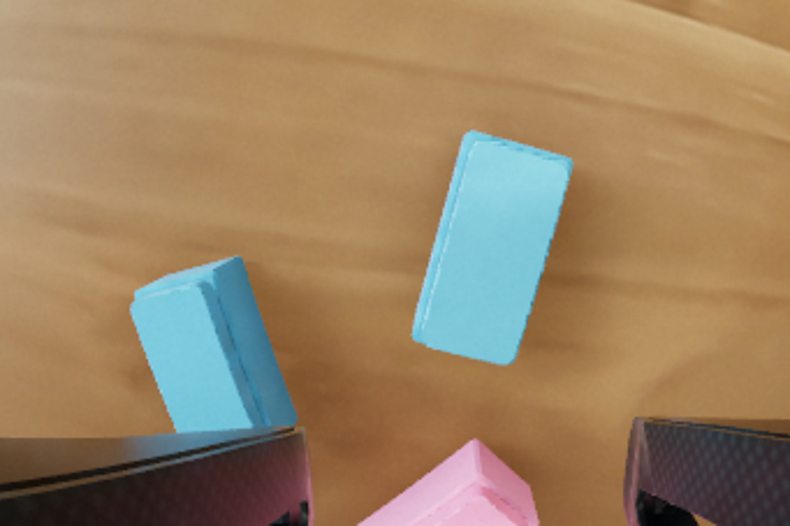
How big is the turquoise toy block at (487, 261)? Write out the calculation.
Real size ≈ 3.9 cm
Opposite edges: (461, 356), (520, 144)
Size in pixels = √((520 − 461)² + (356 − 144)²) = 220 px
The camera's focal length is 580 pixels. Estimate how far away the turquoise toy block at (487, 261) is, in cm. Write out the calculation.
Distance from the camera = focal length × real size / size in pixels = 580 × 3.9 / 220 = 10.3 cm
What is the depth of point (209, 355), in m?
0.099
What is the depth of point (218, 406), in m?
0.100
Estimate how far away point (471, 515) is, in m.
0.103
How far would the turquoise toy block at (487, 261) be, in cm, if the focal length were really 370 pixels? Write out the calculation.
Distance from the camera = focal length × real size / size in pixels = 370 × 3.9 / 220 = 6.6 cm
